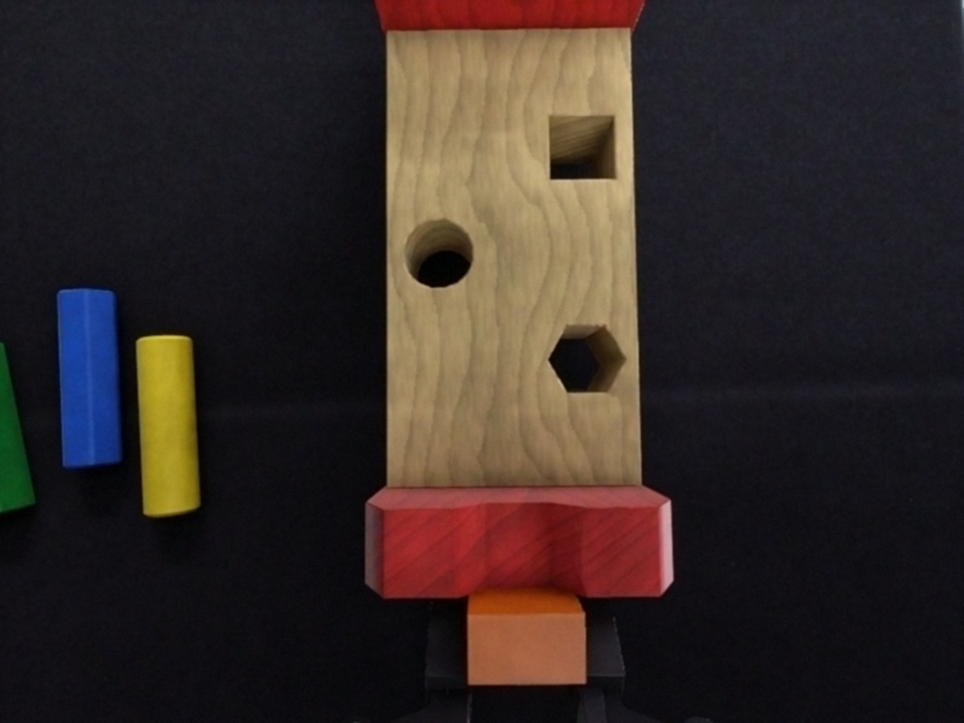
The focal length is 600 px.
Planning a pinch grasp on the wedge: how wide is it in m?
0.020 m
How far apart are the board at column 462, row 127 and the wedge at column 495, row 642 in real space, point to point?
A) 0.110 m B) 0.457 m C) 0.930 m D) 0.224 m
A) 0.110 m
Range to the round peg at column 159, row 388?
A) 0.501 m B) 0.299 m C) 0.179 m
C) 0.179 m
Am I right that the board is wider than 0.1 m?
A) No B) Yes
A) No
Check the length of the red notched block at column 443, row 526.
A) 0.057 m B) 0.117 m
A) 0.057 m
